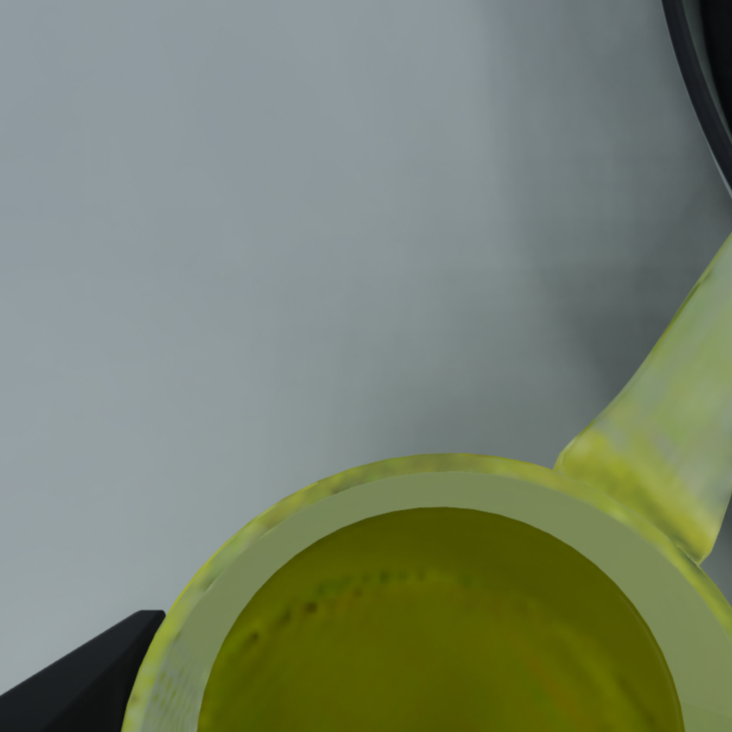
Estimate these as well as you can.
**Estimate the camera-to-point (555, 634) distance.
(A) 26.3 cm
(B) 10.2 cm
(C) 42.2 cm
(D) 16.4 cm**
B

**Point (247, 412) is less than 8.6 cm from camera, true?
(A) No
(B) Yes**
A

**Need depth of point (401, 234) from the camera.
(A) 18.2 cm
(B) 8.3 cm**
A

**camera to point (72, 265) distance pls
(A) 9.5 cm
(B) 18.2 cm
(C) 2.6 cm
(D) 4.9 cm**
B

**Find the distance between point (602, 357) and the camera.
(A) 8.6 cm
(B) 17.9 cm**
B

